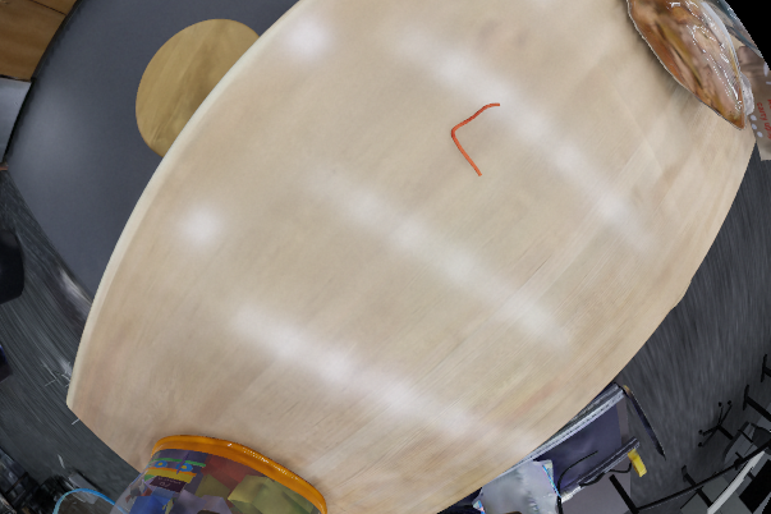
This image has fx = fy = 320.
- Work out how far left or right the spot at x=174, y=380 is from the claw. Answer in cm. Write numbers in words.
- Twenty-three centimetres left.
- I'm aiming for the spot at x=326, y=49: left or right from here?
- Left.
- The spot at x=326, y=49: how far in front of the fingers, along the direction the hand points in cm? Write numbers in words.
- Twenty-one centimetres.
